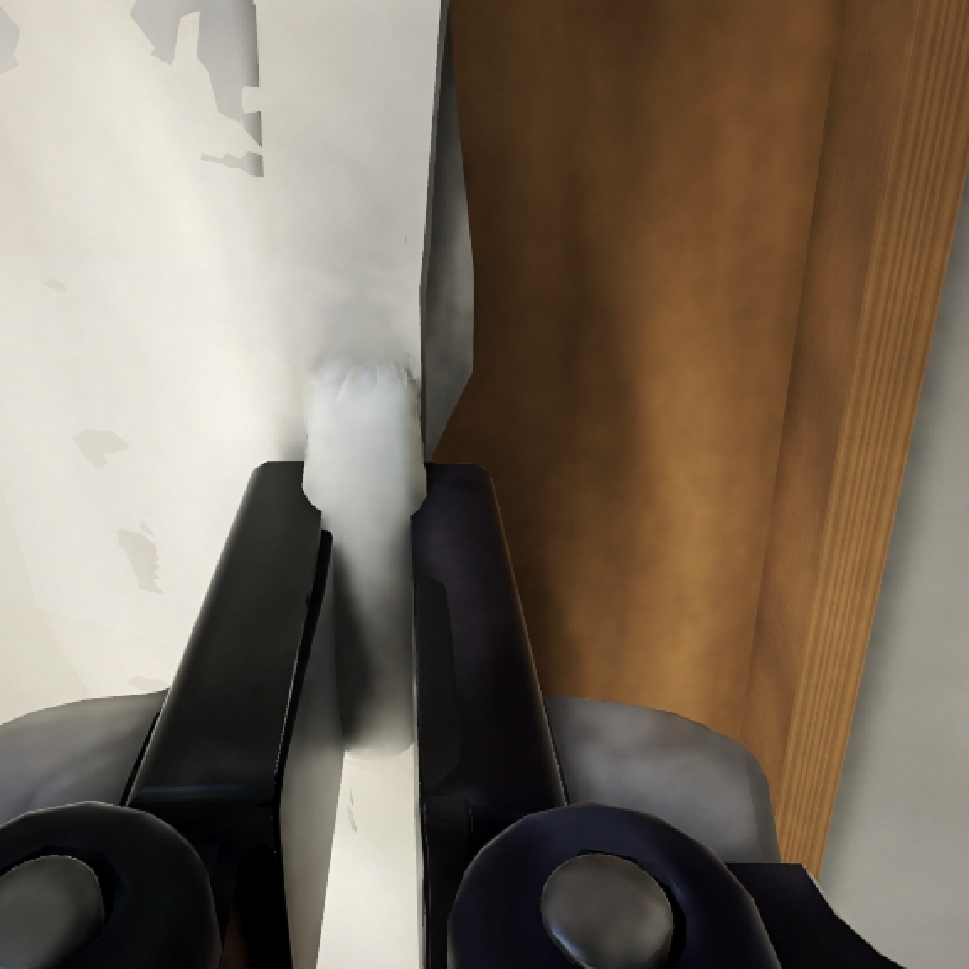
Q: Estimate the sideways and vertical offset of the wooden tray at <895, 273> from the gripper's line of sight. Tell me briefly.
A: 5.4cm to the right and 1.7cm up should do it.
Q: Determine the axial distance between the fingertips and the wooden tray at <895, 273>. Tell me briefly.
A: Estimated 2.8cm.
